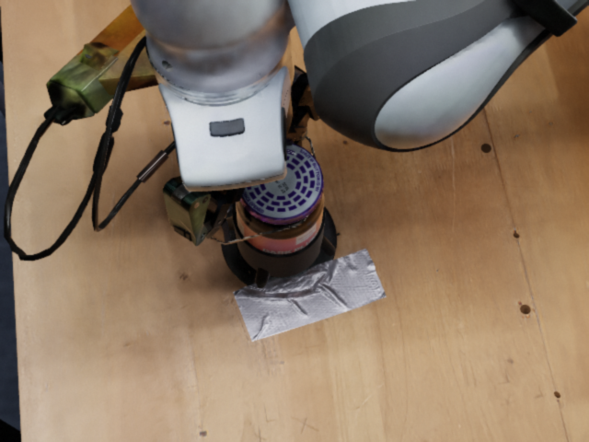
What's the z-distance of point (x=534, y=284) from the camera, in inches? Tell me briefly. The depth is 32.2 inches.
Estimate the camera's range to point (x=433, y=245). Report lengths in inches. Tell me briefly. I'd say 32.7 inches.
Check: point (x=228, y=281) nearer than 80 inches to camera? yep
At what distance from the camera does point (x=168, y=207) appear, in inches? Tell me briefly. I'd estimate 26.1 inches.
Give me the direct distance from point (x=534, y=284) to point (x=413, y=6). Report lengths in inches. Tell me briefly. My estimate is 17.6 inches.
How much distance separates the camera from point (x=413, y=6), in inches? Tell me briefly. It's roughly 17.0 inches from the lens.
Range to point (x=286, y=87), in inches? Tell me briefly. Roughly 22.3 inches from the viewpoint.
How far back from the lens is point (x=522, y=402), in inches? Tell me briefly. It's about 30.7 inches away.
